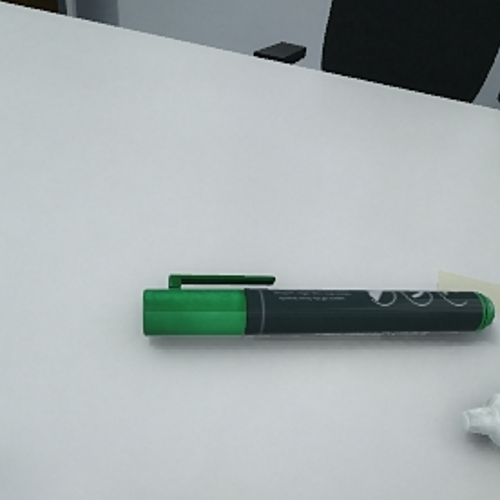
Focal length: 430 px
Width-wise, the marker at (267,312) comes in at 0.015 m.
